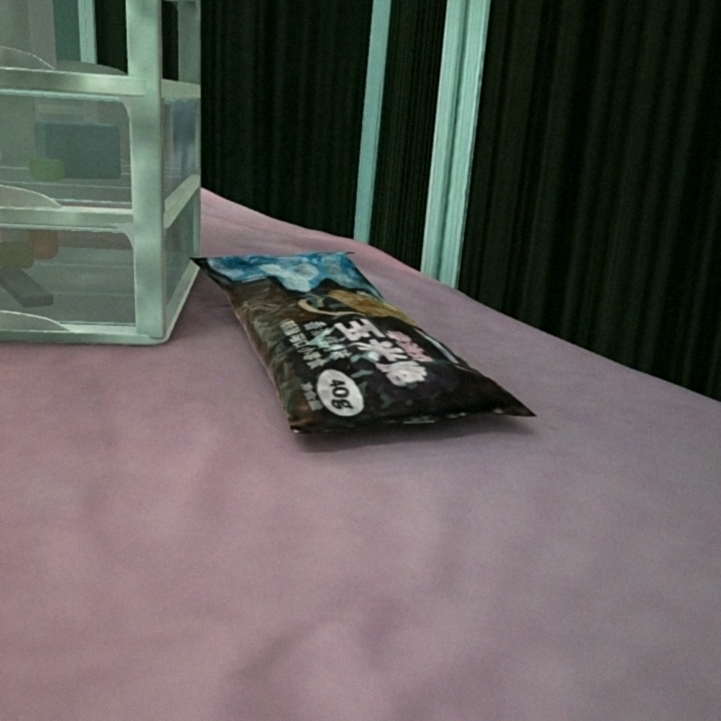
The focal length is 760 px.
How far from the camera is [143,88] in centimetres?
35.0

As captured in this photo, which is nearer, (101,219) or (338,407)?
(338,407)

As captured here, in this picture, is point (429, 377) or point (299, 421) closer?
point (299, 421)

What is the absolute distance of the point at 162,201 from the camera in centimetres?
37.1

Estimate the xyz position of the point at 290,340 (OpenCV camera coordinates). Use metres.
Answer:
(-0.032, -0.009, 0.346)

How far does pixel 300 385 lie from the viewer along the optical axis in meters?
0.31

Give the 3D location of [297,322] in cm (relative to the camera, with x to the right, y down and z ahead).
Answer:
(-3.0, -1.8, 36.1)

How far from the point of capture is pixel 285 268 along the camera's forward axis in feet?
1.43

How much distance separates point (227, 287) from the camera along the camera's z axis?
42.2 cm

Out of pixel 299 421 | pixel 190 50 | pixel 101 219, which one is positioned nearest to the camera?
pixel 299 421

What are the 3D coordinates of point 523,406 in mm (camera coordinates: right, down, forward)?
(67, 19, 313)

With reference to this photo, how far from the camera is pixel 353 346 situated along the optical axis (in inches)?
13.21

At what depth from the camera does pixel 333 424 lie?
287mm

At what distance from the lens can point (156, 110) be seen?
0.35 m

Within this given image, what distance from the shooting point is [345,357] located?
1.073 feet

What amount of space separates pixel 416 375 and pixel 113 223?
0.17 meters

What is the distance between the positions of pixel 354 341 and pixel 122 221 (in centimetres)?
12.9

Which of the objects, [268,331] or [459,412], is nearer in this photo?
[459,412]

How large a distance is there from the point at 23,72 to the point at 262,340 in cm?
16.1

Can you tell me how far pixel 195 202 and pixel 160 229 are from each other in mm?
202

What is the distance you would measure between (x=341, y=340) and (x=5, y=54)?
0.20 metres

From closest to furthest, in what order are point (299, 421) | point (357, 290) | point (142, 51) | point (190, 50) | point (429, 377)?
1. point (299, 421)
2. point (429, 377)
3. point (142, 51)
4. point (357, 290)
5. point (190, 50)

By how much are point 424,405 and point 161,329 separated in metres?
0.16
